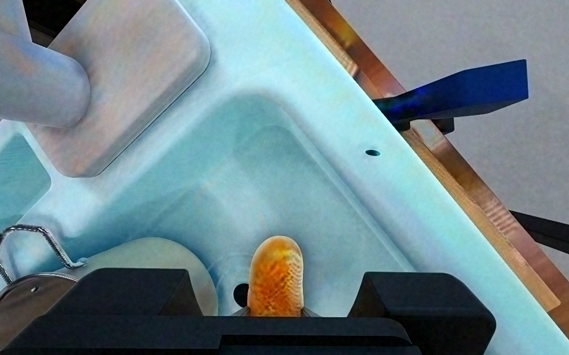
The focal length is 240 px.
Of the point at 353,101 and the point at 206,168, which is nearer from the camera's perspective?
the point at 353,101

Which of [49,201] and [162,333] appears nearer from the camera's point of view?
[162,333]

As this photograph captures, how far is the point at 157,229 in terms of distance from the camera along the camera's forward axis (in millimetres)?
171

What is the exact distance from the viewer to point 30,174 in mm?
144

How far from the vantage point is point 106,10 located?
9.4cm

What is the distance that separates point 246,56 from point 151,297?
8.6cm

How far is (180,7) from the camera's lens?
8.9 cm

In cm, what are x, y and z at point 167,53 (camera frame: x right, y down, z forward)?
(-4.4, -4.7, 9.0)

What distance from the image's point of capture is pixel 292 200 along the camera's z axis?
0.151 m

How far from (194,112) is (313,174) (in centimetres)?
7.8

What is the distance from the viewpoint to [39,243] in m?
0.117

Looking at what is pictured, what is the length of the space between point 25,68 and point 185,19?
0.175 ft

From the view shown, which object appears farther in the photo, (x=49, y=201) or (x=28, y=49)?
(x=49, y=201)

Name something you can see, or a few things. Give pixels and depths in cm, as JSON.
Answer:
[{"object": "orange brown bread roll", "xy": [270, 267], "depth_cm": 12.9}, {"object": "faucet", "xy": [142, 50], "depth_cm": 9.2}]

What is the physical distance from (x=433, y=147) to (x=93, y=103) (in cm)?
19.6

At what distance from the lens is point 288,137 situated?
0.489 ft

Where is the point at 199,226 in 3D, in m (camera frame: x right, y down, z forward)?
(-0.059, 0.033, 0.165)

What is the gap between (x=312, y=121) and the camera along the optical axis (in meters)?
0.090
